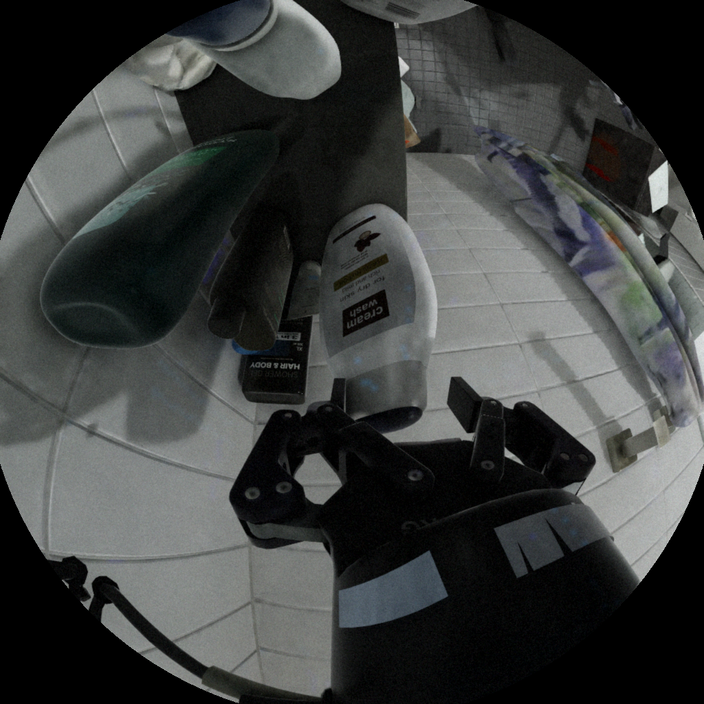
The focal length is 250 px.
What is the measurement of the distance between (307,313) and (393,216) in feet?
0.430

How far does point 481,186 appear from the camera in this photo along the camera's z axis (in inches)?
23.74

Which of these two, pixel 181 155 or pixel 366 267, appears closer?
pixel 181 155

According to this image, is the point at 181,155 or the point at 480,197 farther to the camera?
the point at 480,197

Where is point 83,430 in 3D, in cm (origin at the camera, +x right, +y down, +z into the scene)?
(-14.1, 4.1, 7.5)

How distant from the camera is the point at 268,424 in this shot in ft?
0.335

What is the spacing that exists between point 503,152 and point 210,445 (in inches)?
32.22

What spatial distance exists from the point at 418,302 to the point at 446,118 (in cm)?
116.9

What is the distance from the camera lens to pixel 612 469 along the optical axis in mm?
178

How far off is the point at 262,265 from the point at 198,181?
11.7 centimetres

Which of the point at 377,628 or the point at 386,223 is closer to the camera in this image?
the point at 377,628

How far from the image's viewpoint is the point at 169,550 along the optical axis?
0.349ft

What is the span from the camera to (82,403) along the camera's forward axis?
0.077 meters

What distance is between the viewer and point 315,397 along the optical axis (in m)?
0.301

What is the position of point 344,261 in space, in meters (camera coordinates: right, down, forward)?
(-0.007, -0.082, 0.221)

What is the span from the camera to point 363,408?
145mm

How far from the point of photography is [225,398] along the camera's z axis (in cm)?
23.2
